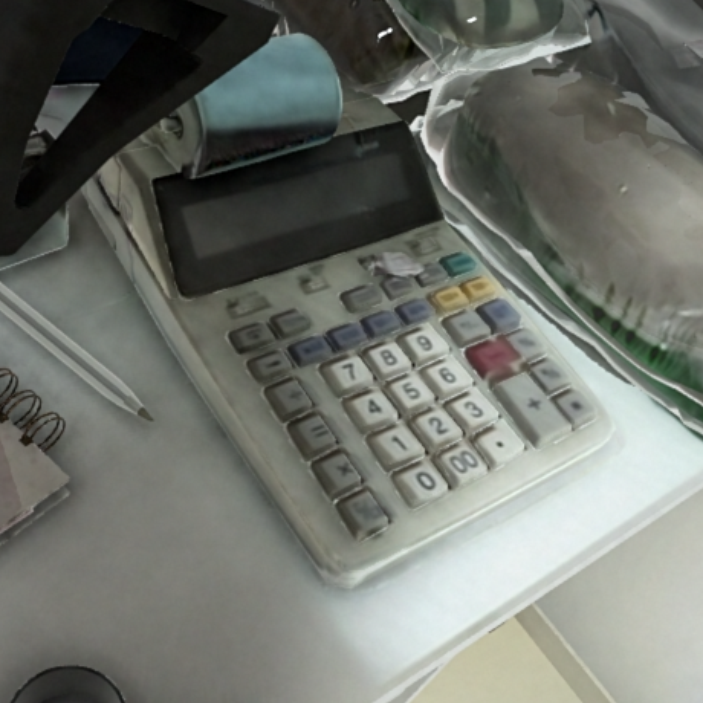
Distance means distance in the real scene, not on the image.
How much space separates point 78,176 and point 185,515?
0.452ft

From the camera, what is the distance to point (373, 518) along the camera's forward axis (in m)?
0.282

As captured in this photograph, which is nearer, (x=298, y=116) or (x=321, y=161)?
(x=298, y=116)

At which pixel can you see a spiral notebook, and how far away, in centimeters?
(38,483), 27.1 centimeters

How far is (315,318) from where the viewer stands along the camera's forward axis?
0.332m

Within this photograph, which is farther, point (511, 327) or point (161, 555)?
point (511, 327)

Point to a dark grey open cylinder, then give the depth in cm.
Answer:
(48, 685), 23.1 cm

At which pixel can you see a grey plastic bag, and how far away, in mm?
[680,49], 374 mm

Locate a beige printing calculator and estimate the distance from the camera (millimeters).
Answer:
(281, 226), 344 millimeters

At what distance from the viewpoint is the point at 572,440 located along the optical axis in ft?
1.092

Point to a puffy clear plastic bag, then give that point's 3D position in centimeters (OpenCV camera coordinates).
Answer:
(634, 204), at (10.7, -5.5, 34.4)

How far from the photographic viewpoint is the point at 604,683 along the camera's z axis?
1.266 m

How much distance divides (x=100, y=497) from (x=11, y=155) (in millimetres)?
148

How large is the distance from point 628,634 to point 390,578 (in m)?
1.019

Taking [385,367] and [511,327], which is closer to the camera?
[385,367]

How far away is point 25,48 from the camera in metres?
0.144

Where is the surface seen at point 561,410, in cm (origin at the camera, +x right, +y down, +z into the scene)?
(7.9, 2.3, 33.5)

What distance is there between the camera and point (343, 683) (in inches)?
10.51

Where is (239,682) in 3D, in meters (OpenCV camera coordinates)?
(-0.034, 0.101, 0.259)

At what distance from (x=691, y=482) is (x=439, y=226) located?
0.483 ft

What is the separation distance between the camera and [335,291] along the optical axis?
0.343m

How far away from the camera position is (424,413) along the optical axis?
31.5 centimetres
